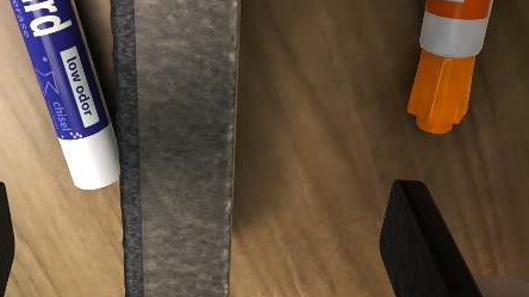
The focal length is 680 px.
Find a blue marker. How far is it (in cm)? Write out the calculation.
Location: (60, 82)
Endpoints: (33, 67), (87, 48)
Span in the image = √((87 − 33)² + (67 − 48)²) = 57 px
Real span ≈ 1.7 cm
Distance from the camera = focal length × real span ÷ span in the image = 680 × 1.7 ÷ 57 = 20.3 cm
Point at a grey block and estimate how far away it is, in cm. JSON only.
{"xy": [170, 24], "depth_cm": 15.6}
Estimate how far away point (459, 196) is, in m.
0.235
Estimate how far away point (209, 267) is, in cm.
18.8
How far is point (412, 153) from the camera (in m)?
0.228
